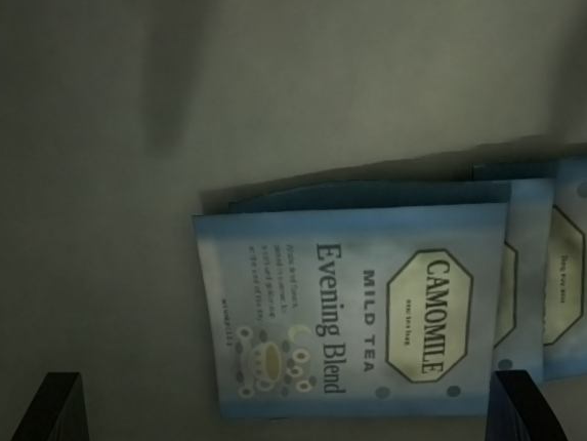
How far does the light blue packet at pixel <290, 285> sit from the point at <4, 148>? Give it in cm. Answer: 7.9 centimetres.
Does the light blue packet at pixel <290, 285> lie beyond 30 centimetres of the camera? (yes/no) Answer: No.
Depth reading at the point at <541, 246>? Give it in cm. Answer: 19.6 centimetres.
